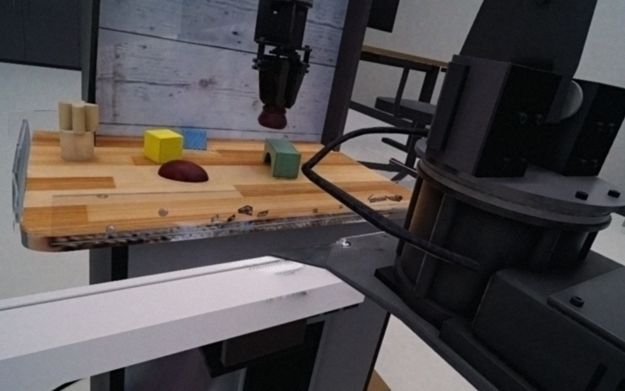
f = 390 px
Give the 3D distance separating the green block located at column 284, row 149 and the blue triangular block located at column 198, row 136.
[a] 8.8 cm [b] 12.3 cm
[b] 12.3 cm
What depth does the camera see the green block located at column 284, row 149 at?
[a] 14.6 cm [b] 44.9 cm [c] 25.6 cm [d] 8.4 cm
[b] 44.9 cm
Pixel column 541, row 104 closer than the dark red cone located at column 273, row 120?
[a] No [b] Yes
[b] Yes
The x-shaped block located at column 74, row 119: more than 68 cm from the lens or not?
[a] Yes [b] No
[b] No
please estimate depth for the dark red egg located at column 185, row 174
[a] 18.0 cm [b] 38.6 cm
[b] 38.6 cm
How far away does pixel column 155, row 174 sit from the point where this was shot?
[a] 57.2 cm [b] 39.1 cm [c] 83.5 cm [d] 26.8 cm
[b] 39.1 cm
